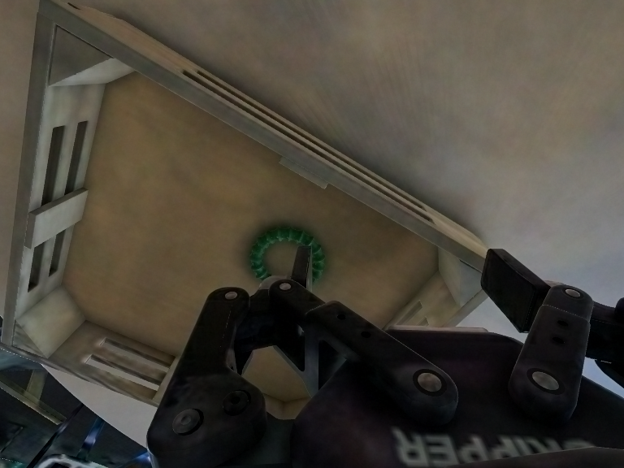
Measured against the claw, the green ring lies left.
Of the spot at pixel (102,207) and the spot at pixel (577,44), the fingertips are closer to the spot at pixel (577,44).
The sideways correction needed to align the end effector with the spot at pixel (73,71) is one hundred sixty-eight millimetres to the left.
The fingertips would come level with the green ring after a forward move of seventy-three millimetres.
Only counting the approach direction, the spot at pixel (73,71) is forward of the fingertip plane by twenty millimetres.
